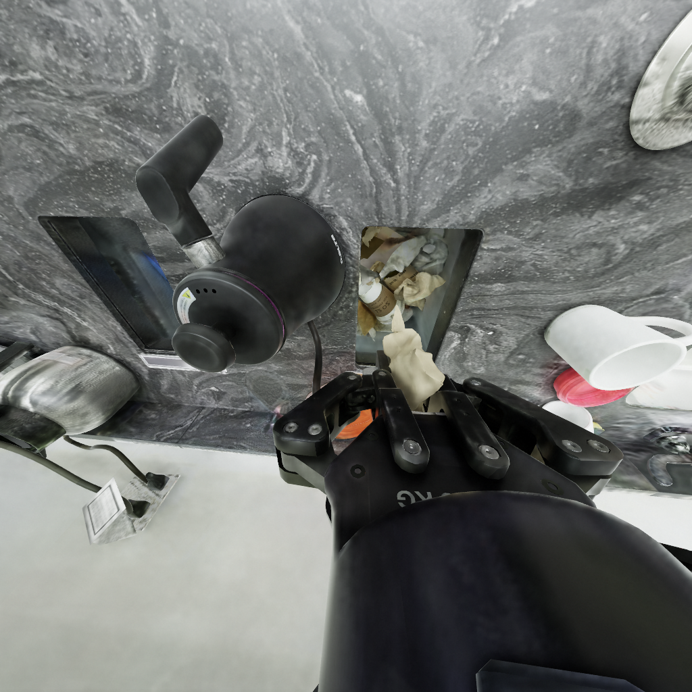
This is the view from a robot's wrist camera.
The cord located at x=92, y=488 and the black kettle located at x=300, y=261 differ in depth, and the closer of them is the black kettle.
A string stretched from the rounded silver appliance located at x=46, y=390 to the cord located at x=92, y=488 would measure 0.20 meters.
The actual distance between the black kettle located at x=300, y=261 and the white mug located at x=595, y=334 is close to 0.36 meters.
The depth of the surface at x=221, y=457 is 0.46 meters.
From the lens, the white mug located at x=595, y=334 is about 0.25 meters away.
